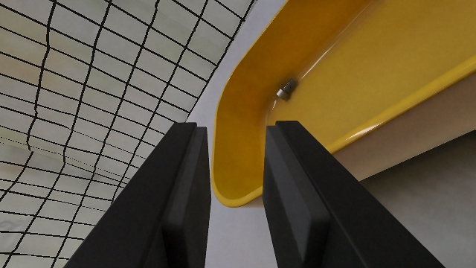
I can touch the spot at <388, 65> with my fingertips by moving 11.4 centimeters right, 2.0 centimeters up and 9.8 centimeters forward.
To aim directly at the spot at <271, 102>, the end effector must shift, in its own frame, down.
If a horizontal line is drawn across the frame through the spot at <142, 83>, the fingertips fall below it.
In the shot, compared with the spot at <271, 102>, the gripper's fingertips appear lower.
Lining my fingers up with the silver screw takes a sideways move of 6.7 centimeters right.
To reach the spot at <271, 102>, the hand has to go right.
